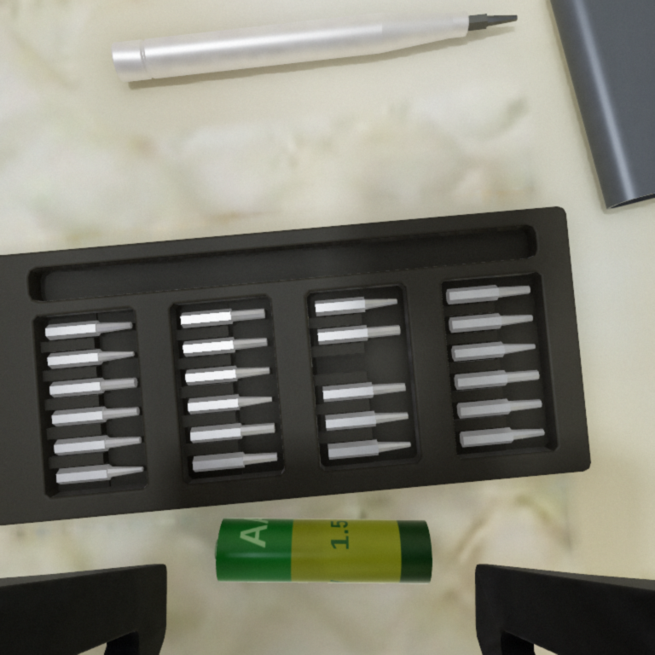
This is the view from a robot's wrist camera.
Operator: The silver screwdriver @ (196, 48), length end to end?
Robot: approx. 3.5 inches
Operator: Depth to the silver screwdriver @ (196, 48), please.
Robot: approx. 4.7 inches
